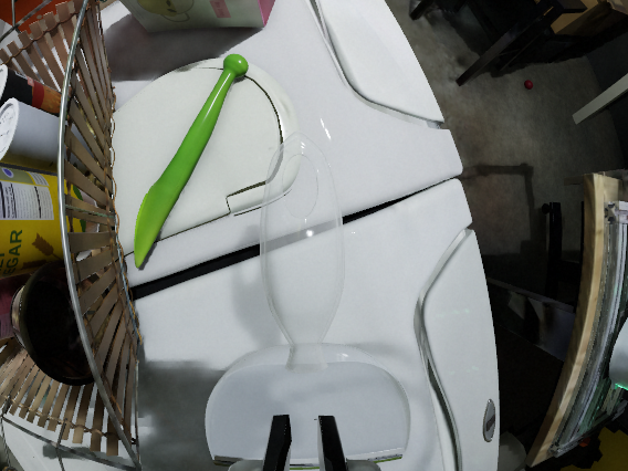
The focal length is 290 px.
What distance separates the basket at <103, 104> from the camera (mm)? 159
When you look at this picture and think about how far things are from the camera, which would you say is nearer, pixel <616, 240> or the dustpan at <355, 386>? dustpan at <355, 386>
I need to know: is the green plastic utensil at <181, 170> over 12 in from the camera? no
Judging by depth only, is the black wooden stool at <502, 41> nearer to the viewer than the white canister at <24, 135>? no
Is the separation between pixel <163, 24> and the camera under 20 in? yes
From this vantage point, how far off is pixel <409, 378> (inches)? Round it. 9
